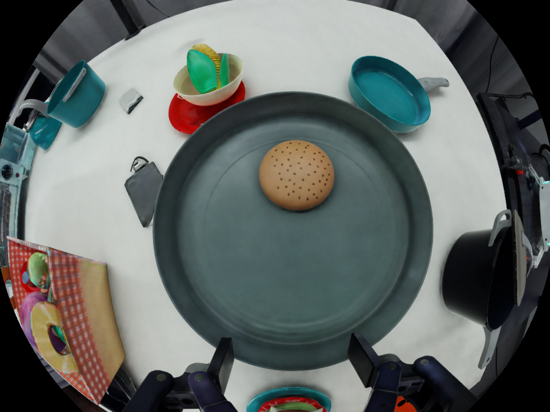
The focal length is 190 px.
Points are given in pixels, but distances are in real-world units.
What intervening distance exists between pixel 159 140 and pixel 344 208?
22.0 centimetres

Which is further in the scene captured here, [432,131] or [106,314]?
[432,131]

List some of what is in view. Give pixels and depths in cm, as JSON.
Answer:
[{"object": "red checkered basket", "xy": [91, 288], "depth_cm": 13.3}, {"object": "small teal pan", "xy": [373, 92], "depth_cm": 19.5}, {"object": "toy burger top bun", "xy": [301, 189], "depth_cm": 15.3}, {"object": "black cooking pot", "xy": [479, 284], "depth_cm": 9.7}]

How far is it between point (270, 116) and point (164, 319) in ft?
0.81

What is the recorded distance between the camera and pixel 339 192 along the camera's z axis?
6.76 inches

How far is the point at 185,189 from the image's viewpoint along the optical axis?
0.565 ft

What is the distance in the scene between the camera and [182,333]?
16.3 centimetres

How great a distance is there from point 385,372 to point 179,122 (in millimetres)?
274

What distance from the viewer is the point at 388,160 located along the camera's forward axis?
168 millimetres

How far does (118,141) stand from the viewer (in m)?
0.20

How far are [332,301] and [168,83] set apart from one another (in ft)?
1.11

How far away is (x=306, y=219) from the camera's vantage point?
0.555 ft

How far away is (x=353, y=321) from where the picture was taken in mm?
152

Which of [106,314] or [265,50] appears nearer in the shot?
[106,314]

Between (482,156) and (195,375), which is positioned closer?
(195,375)

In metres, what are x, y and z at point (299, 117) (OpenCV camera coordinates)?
(0.025, -0.089, 0.181)

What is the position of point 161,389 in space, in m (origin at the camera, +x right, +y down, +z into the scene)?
(-0.049, 0.080, 0.046)

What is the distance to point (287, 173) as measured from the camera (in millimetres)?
154
